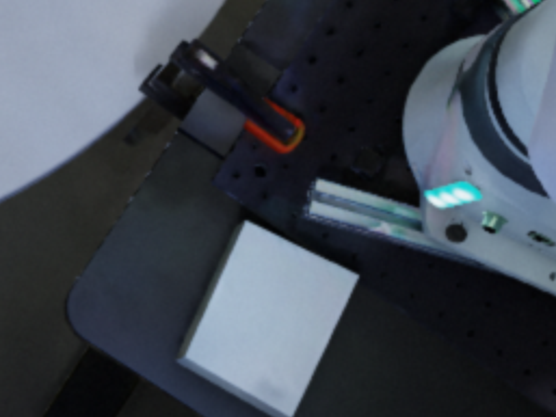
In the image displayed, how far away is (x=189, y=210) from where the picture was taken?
4.013 ft

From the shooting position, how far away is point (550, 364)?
1.249 meters

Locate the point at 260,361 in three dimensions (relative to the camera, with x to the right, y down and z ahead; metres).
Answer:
(-0.011, 0.104, 1.177)

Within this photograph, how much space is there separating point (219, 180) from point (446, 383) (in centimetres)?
22.0

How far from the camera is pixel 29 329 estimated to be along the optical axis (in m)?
2.034

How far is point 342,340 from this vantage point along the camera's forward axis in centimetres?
123.3

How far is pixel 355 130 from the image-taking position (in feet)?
4.078

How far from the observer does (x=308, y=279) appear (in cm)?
119.3

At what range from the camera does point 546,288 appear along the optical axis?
1.214 m

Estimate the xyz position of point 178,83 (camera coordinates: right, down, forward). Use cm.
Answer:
(-7.2, -9.1, 126.3)

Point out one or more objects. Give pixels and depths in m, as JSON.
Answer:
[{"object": "white box", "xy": [273, 286], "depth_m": 1.187}]

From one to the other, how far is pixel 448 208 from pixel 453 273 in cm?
6.1

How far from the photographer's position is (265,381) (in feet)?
3.856
